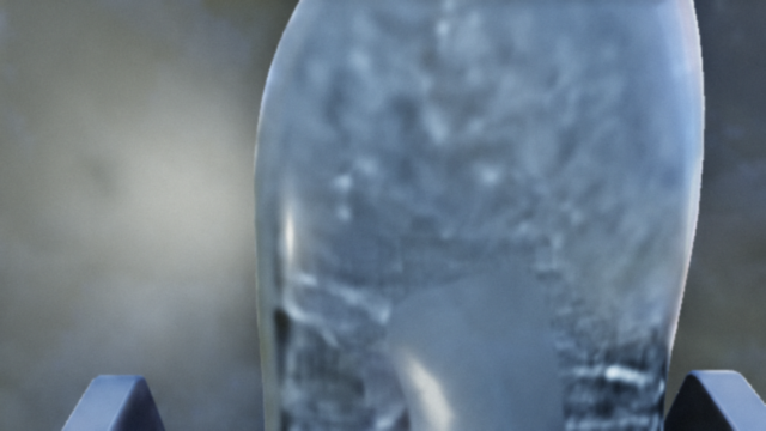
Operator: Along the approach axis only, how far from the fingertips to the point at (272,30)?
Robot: 2 inches
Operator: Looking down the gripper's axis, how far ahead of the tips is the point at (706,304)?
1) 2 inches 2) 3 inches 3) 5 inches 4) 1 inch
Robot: 4
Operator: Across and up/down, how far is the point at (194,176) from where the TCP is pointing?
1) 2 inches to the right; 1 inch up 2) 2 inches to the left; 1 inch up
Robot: 2
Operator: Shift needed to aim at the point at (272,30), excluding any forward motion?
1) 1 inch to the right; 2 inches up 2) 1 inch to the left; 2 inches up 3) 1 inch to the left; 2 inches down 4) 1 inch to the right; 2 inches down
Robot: 2
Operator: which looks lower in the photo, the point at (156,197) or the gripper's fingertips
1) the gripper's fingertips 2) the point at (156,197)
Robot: 1
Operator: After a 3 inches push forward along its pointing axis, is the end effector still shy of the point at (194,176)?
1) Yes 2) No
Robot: 2
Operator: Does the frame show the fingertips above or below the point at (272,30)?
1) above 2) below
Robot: 2
